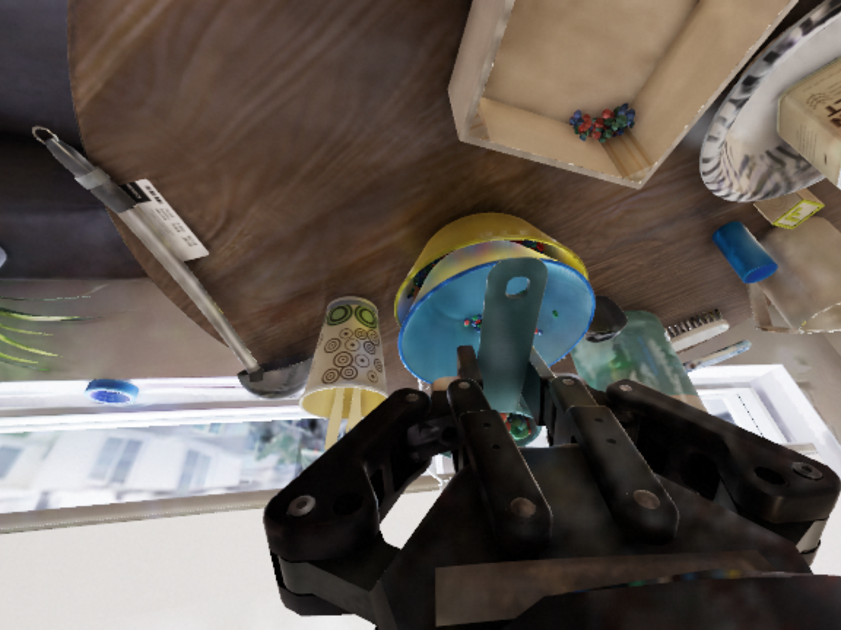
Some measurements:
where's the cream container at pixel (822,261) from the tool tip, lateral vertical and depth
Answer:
Go 13 inches right, 1 inch up and 6 inches forward.
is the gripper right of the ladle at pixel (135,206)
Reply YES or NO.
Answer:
YES.
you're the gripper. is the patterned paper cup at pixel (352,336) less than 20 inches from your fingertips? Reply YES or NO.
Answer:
YES.
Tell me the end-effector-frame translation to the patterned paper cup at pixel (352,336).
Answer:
The fingertips will meet the patterned paper cup at pixel (352,336) after a gripper-frame move of 4 inches left, 2 inches down and 7 inches forward.
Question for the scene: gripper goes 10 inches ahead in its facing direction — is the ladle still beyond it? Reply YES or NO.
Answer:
NO.
